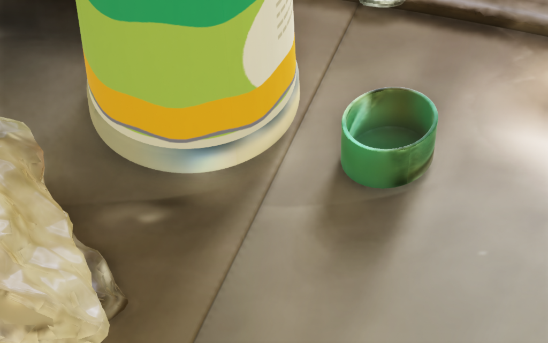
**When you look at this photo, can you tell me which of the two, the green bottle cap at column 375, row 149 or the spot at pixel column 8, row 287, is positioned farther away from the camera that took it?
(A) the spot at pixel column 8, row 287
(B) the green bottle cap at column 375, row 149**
B

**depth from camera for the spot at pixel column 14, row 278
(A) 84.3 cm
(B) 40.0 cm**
A

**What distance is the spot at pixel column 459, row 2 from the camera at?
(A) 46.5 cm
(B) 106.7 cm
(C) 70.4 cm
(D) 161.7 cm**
B

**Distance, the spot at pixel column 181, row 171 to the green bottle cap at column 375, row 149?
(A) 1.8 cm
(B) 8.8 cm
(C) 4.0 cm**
B

